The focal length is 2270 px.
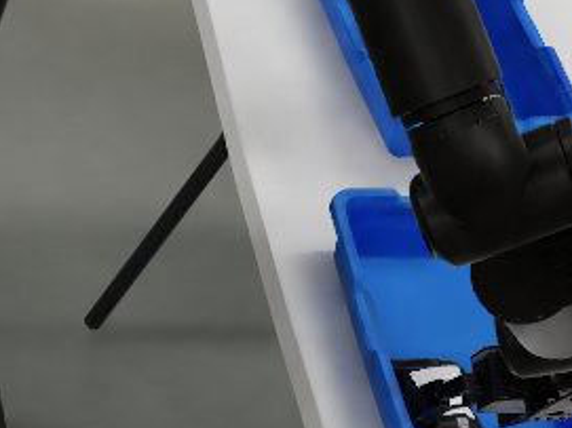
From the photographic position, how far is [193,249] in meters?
3.306

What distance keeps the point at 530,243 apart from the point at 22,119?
176.9cm

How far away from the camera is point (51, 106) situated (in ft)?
11.181

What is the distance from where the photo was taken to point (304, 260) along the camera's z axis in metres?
2.295

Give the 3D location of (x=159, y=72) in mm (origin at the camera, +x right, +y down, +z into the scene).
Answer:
(-196, -219, 3528)

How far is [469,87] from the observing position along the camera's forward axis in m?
1.580

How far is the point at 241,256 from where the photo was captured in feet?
10.919

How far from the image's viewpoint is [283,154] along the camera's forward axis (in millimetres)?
2385

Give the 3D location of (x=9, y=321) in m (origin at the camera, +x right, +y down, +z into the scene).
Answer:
(-0.376, 0.146, 3.114)

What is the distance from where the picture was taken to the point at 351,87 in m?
2.488

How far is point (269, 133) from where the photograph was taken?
7.871 ft

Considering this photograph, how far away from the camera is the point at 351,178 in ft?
7.856

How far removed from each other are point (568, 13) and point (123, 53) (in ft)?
3.352

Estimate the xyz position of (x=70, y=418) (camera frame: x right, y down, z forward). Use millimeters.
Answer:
(-286, 272, 3038)
